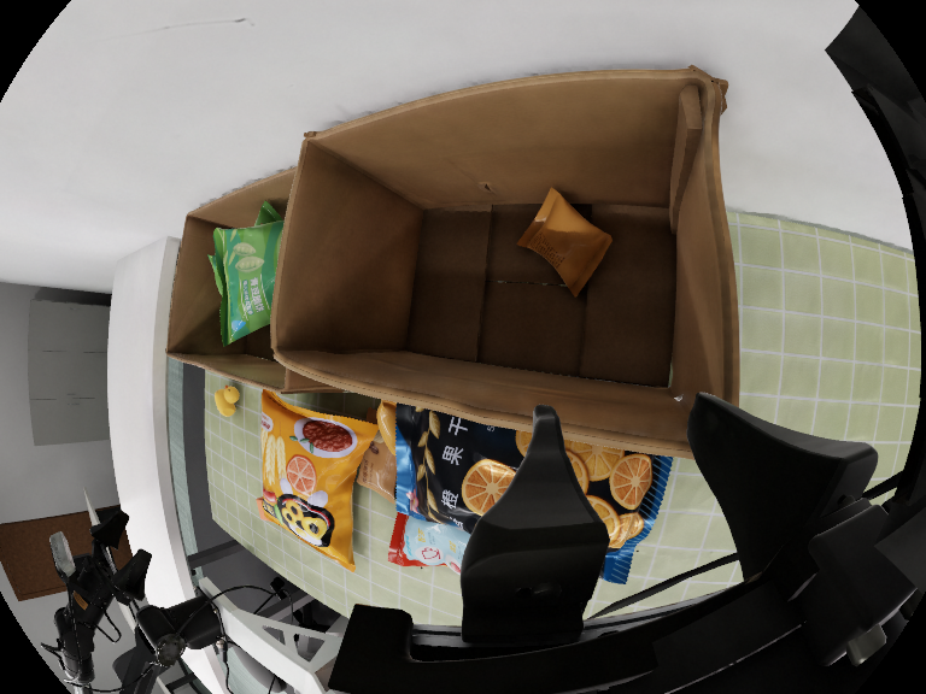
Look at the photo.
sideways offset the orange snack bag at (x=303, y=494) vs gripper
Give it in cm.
24.6 centimetres left or so.
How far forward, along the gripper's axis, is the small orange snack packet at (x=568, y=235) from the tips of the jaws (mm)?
201 millimetres in the pointing direction.
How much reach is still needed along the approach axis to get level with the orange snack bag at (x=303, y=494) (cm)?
15.1 centimetres.
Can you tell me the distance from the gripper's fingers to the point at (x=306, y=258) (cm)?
My estimate: 23.8 centimetres.
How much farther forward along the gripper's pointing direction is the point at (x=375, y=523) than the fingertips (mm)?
The point at (x=375, y=523) is 189 millimetres ahead.
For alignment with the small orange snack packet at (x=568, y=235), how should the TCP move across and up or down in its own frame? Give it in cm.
Shift 1.7 centimetres right and 5.1 centimetres up.
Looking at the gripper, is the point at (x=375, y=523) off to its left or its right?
Left, as far as I can tell.
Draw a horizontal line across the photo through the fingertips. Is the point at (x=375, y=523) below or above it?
The point at (x=375, y=523) appears below the fingertips in the photo.
